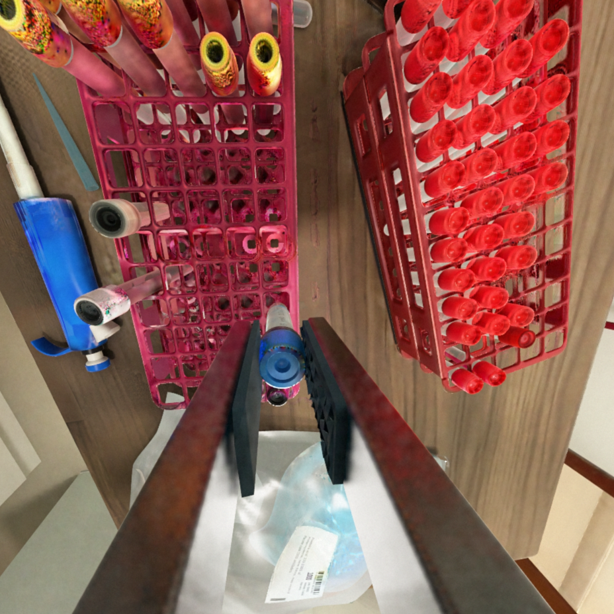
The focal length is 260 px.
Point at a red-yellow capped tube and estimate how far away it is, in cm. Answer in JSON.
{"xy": [45, 41], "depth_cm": 9.6}
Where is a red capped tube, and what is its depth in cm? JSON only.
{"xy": [418, 61], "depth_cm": 12.4}
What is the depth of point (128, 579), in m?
0.021
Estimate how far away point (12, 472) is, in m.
1.013
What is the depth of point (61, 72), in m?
0.175
